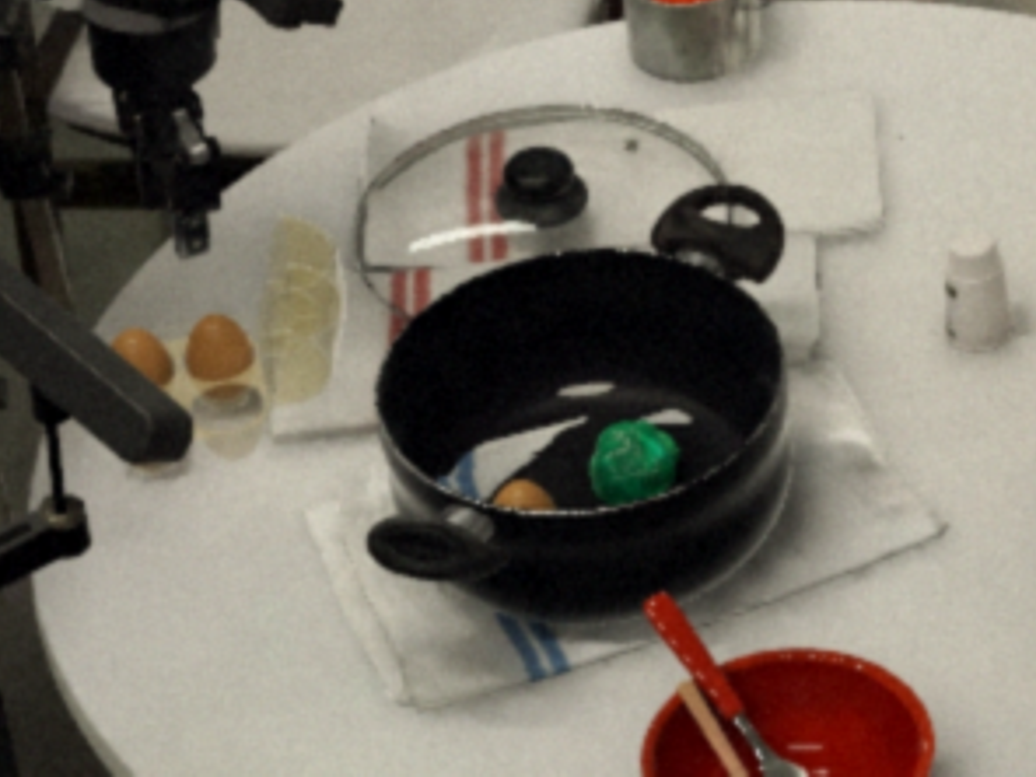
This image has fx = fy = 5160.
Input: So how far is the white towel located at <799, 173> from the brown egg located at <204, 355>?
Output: 1.4 ft
